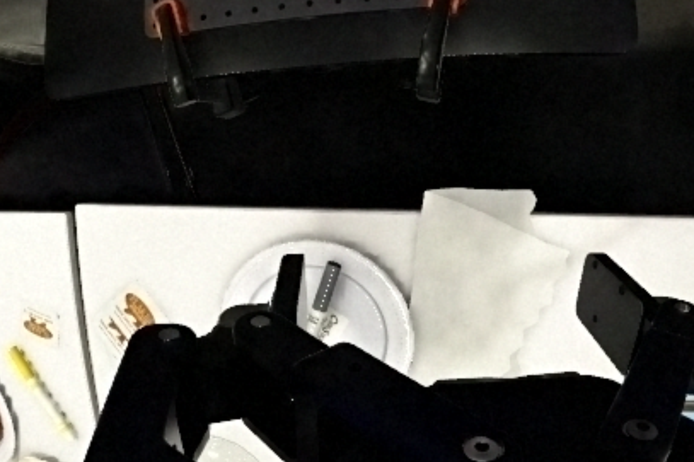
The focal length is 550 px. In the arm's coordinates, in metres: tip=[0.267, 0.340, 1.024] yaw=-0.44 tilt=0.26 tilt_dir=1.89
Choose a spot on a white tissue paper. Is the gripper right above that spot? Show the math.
White tissue paper: pixel (469, 253)
Going straight down, the gripper lands at: (438, 156)
Gap right in the image ≈ 0.029 m
Gap up in the image ≈ -0.061 m
Image right, in the arm's axes = (cos(yaw), sin(yaw)) = (cos(-0.44), sin(-0.44)) = (0.905, -0.426)
Image up, in the arm's axes = (-sin(yaw), cos(yaw)) = (0.426, 0.905)
Move = gap right × image right + gap up × image up = 0.029 × (0.905, -0.426) + (-0.061) × (0.426, 0.905) = (0.000, -0.068) m
Target = tip + move = (0.267, 0.340) + (0.000, -0.068) = (0.267, 0.272) m
Distance to move = √(0.000² + (-0.068)²) = 0.068 m
Lined up (within 0.02 m)? 0.068 ≥ 0.02, so no
